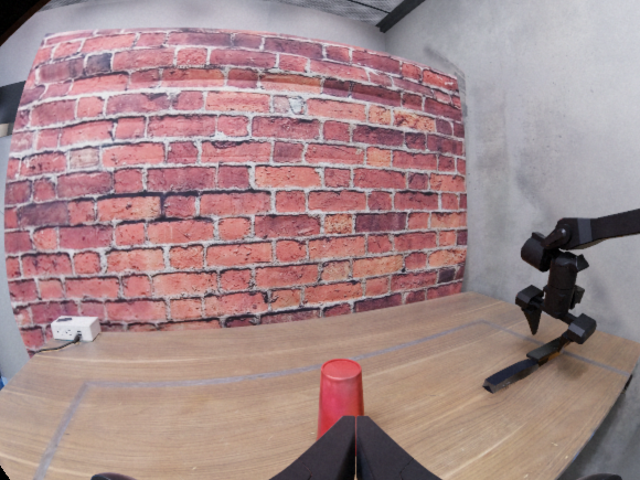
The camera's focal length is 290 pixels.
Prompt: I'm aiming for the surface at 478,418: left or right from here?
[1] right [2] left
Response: 1

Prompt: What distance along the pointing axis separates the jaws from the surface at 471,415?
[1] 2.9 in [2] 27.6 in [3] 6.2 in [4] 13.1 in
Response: 4

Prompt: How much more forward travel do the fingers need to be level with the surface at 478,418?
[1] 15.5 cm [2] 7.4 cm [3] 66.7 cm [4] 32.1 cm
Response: 4

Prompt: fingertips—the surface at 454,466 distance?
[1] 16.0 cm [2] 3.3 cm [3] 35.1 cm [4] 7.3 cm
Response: 3

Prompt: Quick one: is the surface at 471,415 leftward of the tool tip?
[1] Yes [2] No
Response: 2

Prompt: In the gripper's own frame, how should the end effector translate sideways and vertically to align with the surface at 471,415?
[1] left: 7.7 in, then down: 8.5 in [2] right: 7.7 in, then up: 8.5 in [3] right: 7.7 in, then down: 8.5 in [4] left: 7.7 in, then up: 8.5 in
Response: 3

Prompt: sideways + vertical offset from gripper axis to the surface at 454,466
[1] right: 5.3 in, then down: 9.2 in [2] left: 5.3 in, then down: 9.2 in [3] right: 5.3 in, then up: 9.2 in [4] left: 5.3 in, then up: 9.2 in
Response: 1

